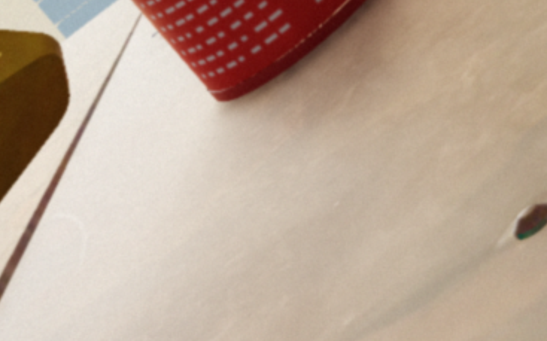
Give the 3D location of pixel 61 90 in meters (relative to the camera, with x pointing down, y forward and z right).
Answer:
(-0.012, 0.305, -0.032)

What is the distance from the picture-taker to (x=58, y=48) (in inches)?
11.87

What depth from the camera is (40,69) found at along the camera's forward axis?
298mm

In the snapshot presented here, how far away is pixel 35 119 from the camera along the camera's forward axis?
0.303 metres

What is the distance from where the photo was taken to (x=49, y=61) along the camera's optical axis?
0.299 metres

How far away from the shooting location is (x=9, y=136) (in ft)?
0.982

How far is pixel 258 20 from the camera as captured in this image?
536mm

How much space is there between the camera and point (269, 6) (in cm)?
53.5

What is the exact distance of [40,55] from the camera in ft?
0.974

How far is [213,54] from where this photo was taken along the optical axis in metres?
0.546
